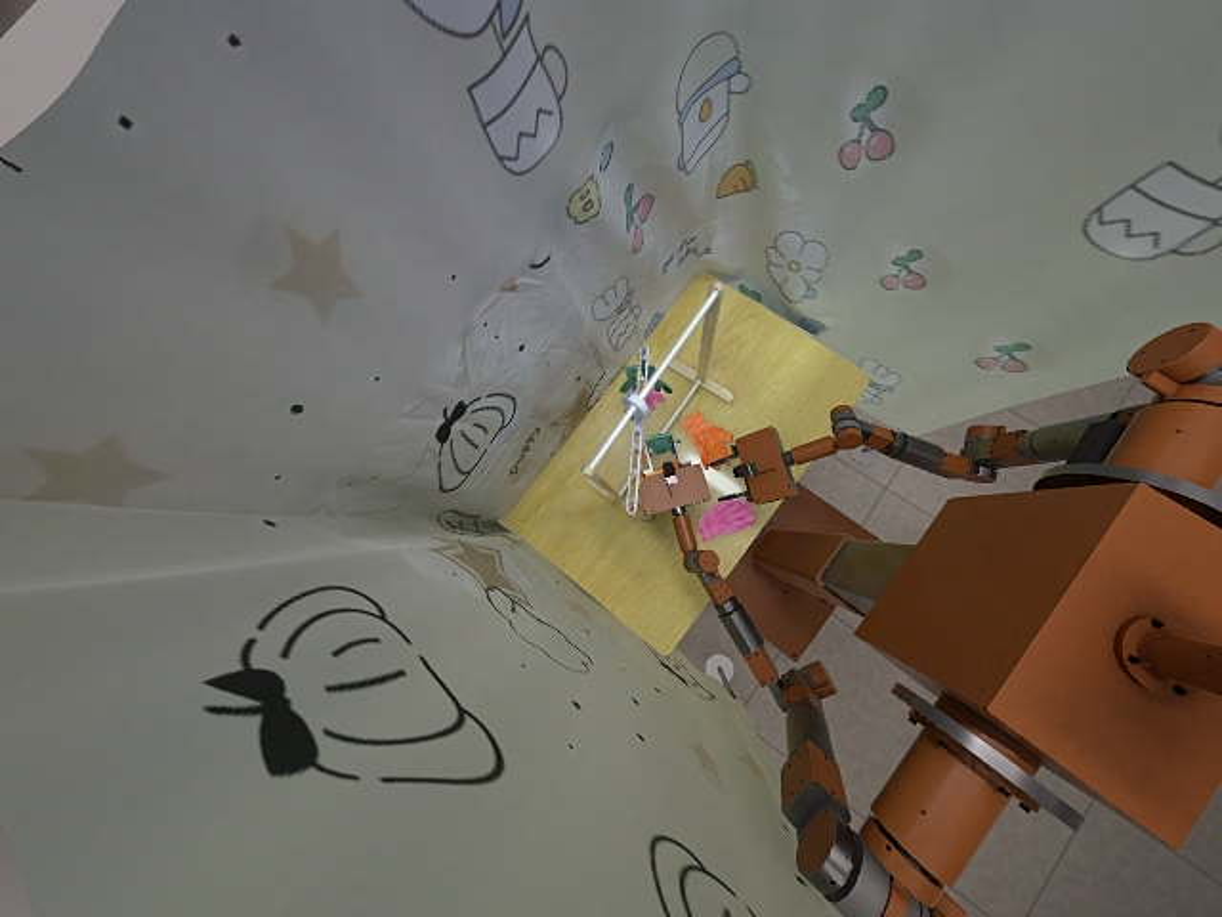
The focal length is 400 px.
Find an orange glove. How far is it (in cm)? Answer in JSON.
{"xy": [697, 426], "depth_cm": 116.7}
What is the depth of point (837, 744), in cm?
164.0
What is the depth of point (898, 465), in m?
1.79
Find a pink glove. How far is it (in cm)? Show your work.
Location: (736, 516)
Edges: (697, 526), (750, 510)
Apparent size = √((750 - 697)² + (526 - 510)²) = 55 px
True size ≈ 15.3 cm
Depth = focal length · true size / apparent size = 400 · 15.3 / 55 = 111.3 cm
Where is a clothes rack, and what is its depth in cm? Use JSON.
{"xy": [709, 321], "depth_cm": 86.0}
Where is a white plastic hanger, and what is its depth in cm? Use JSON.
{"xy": [642, 383], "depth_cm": 88.0}
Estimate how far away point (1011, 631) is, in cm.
40.0
